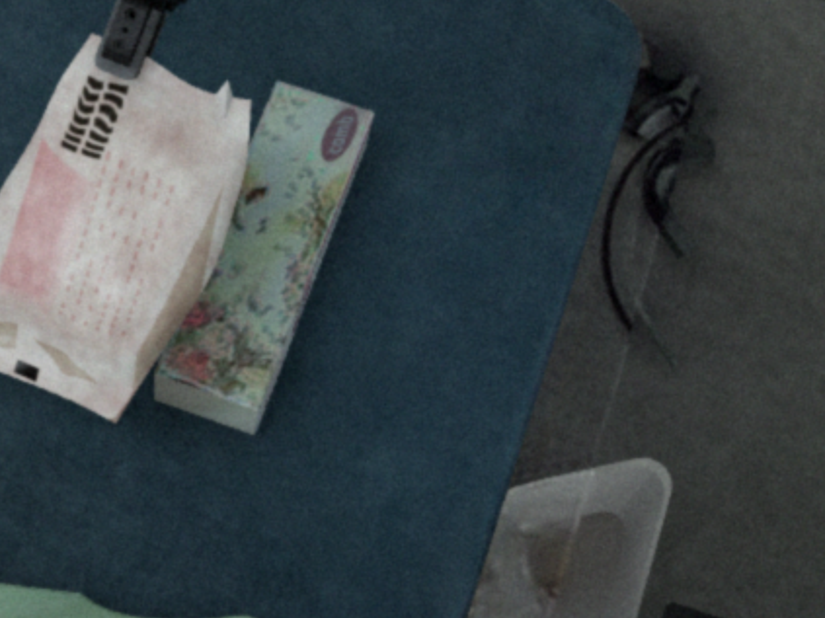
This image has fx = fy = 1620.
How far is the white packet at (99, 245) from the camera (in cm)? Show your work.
True span ≈ 16.8 cm
Opposite edges: (39, 387), (172, 74)
Span in the image = √((172 - 39)² + (387 - 74)²) = 340 px
Distance from the camera = focal length × true span / span in the image = 1620 × 16.8 / 340 = 80.0 cm
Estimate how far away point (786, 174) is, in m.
1.899
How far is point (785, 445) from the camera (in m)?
1.760
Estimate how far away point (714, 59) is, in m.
1.948
